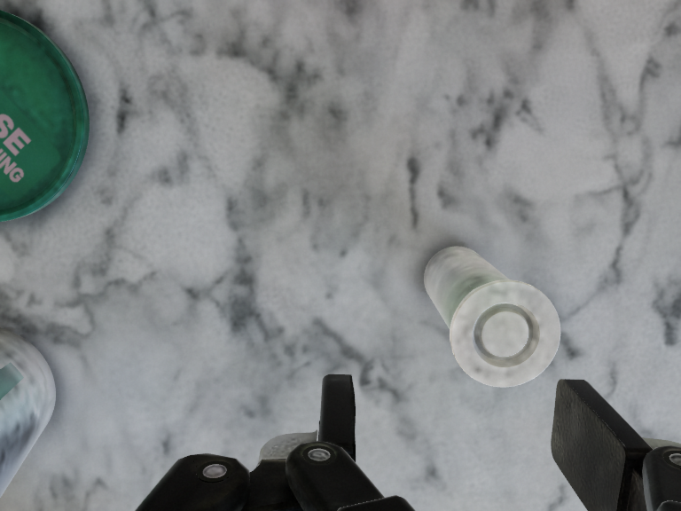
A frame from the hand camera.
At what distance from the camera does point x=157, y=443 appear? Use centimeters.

It's roughly 30.4 centimeters from the lens.

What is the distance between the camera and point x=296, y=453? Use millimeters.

That's 119 millimeters.

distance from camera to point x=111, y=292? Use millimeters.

I'd estimate 291 millimeters.

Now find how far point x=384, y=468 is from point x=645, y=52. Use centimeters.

Close to 21.6 centimeters.

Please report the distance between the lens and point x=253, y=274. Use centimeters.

I'd estimate 29.0 centimeters.

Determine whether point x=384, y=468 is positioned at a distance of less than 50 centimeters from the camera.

Yes

